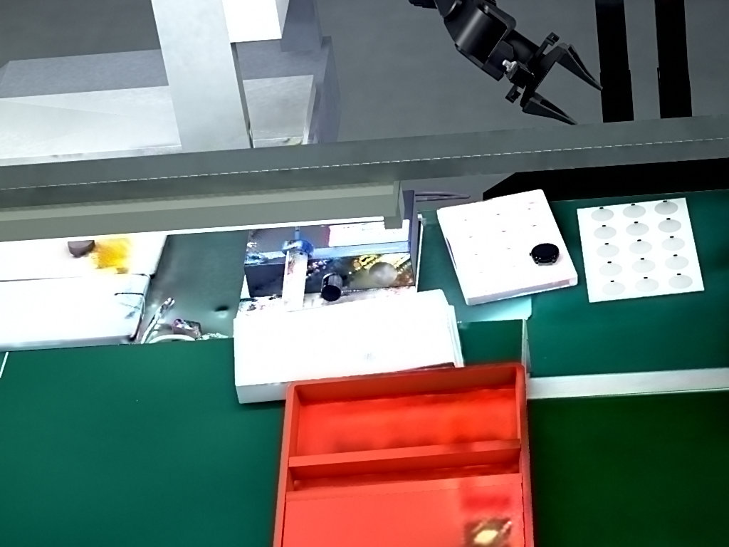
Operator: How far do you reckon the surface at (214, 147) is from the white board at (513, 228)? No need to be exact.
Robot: 0.5 metres
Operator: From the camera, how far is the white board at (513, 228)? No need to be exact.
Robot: 3.3 metres
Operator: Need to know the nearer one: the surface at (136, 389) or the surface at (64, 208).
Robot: The surface at (64, 208)
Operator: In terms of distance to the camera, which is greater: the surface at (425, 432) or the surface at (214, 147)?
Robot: The surface at (214, 147)
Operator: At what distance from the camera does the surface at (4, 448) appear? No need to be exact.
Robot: 2.9 metres
